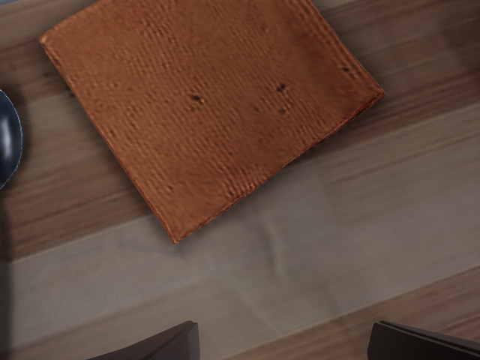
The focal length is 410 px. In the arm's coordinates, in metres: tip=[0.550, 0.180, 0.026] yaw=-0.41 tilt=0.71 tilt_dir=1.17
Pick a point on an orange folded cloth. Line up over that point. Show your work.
Orange folded cloth: at (201, 125)
Where the gripper would land: (269, 311)
Error right in the image ≈ -0.025 m
Error up in the image ≈ 0.068 m
Image right, in the arm's axes = (cos(yaw), sin(yaw)) = (cos(-0.41), sin(-0.41)) = (0.917, -0.399)
Image up, in the arm's axes = (-sin(yaw), cos(yaw)) = (0.399, 0.917)
Move = error right × image right + error up × image up = -0.025 × (0.917, -0.399) + 0.068 × (0.399, 0.917) = (0.004, 0.072) m
New position = tip + move = (0.550, 0.180) + (0.004, 0.072) = (0.554, 0.252) m
Distance to move = √(0.004² + 0.072²) = 0.072 m
Lined up before moving (within 0.02 m)? 0.072 ≥ 0.02, so no
